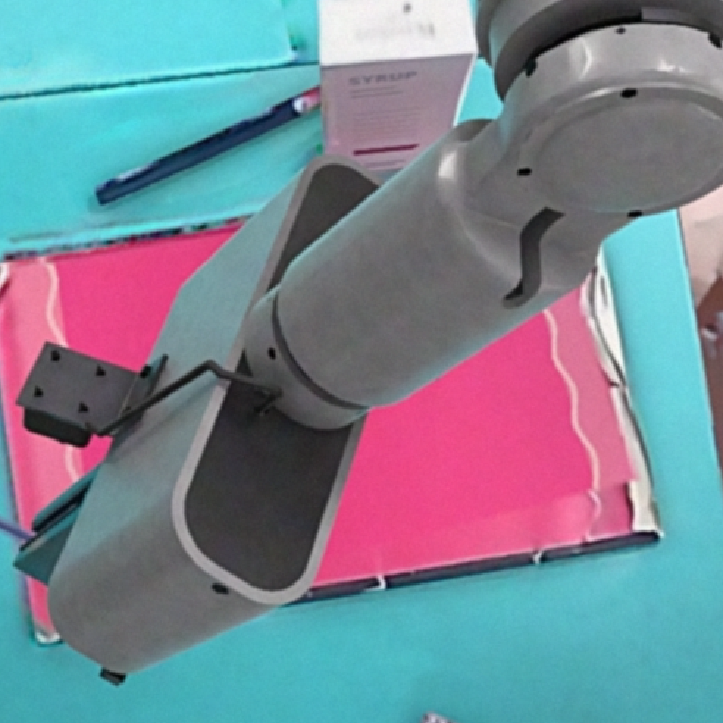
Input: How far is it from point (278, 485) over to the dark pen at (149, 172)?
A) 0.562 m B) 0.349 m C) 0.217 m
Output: B) 0.349 m
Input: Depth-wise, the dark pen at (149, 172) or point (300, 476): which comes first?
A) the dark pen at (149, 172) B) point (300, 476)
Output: B) point (300, 476)
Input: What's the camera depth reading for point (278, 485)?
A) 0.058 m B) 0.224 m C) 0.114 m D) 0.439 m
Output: D) 0.439 m
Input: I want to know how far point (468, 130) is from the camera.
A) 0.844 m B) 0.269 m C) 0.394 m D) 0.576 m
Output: C) 0.394 m
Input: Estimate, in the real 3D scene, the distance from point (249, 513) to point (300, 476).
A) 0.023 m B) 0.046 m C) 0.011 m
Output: A) 0.023 m
